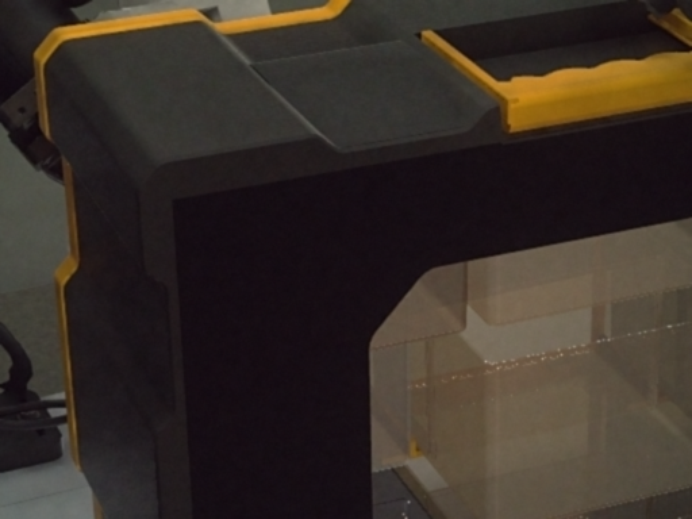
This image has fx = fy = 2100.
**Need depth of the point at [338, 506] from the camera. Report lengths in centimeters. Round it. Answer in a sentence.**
In camera coordinates, the point at [338, 506] has a depth of 82 centimetres.

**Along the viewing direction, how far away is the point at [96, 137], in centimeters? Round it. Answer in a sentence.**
The camera sees the point at [96, 137] at a depth of 78 centimetres.

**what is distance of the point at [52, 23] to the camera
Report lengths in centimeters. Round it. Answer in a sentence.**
As far as I can tell, the point at [52, 23] is 97 centimetres from the camera.

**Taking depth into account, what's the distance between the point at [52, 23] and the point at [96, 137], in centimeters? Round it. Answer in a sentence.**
The actual distance between the point at [52, 23] and the point at [96, 137] is close to 21 centimetres.

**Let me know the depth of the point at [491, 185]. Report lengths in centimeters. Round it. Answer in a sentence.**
The distance from the camera to the point at [491, 185] comes out to 78 centimetres.

